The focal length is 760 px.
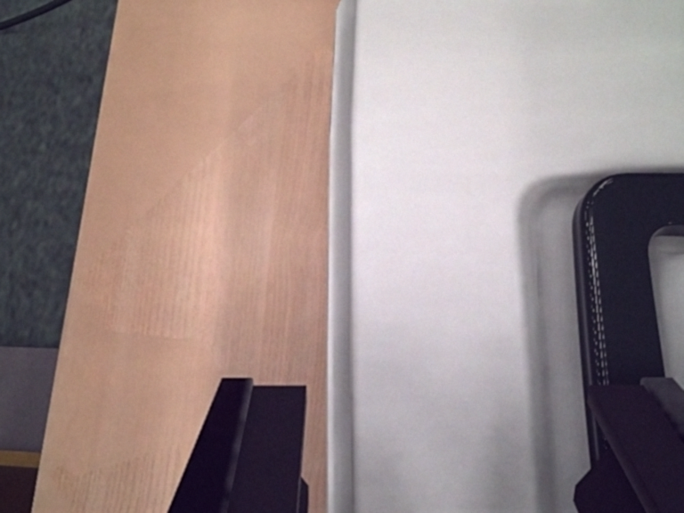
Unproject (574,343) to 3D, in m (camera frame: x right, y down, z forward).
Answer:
(0.042, 0.016, 0.137)

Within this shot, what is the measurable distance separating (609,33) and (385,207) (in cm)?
5.5

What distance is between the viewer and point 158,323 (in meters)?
0.298

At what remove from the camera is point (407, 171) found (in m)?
0.145

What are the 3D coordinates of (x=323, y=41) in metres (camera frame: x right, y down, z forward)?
(-0.008, -0.092, 0.325)

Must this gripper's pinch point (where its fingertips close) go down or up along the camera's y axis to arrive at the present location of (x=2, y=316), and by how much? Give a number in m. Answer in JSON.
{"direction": "down", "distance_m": 0.052}

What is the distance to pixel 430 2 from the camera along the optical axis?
155mm

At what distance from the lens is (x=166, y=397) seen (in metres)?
0.288

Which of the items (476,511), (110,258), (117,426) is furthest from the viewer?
(110,258)

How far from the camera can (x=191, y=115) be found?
32.4 centimetres

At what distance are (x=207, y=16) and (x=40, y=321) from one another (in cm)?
75.3

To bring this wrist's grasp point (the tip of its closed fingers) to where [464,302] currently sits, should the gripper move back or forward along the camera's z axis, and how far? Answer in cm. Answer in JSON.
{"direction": "forward", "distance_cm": 2.5}

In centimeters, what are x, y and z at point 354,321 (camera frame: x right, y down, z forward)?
(0.2, 1.2, 13.8)

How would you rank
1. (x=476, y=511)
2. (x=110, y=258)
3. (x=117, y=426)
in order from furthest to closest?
1. (x=110, y=258)
2. (x=117, y=426)
3. (x=476, y=511)

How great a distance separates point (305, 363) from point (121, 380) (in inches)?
2.83

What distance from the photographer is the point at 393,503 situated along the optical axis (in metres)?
0.127

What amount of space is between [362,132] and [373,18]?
0.026 metres

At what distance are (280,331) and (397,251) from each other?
0.511 feet

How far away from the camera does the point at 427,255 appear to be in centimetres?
13.9

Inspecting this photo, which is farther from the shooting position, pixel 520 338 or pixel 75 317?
pixel 75 317

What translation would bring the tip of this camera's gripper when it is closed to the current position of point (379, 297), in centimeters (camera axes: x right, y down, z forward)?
(-0.8, -1.9, 2.8)

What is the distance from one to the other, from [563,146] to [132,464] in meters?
0.209

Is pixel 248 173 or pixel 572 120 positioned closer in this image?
pixel 572 120

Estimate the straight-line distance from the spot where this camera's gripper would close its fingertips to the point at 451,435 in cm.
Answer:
1.9

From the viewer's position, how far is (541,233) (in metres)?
0.144

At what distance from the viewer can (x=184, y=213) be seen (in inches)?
12.22
